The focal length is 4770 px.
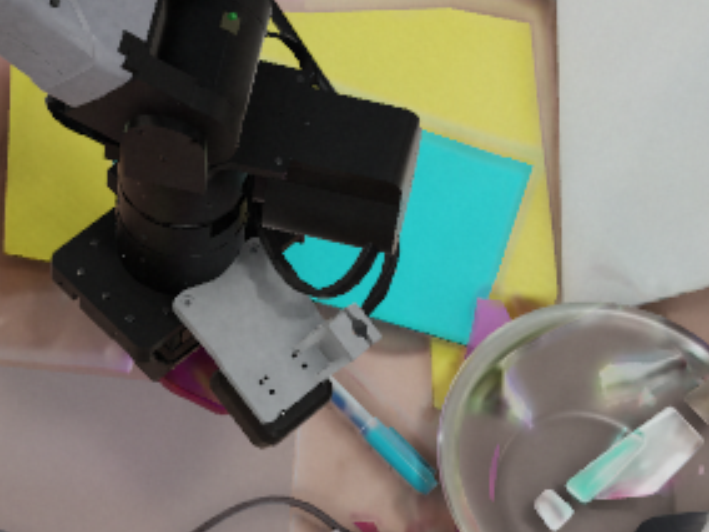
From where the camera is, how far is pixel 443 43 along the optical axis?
2.40 m

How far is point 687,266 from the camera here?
231.2cm

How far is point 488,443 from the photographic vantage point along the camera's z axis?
7.611ft

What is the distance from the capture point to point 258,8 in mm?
1989

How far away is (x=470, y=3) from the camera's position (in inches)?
95.28

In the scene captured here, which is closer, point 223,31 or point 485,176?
point 223,31

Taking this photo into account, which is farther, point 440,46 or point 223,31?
point 440,46

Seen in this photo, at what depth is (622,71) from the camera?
2373mm

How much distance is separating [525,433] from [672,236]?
4.76 inches

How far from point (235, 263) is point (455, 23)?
0.33 meters

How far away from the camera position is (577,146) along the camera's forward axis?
2.38 m

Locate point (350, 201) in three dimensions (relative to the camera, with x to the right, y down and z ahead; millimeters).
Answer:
(-2, -28, 2031)

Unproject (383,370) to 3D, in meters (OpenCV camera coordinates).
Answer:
(0.014, 0.051, 2.336)

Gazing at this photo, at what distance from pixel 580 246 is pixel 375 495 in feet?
0.55

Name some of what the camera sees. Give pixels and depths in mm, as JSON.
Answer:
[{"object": "white teal slab", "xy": [635, 453], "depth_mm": 2301}]

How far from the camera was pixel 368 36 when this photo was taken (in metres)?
2.40

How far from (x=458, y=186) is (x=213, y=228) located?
31.3 centimetres
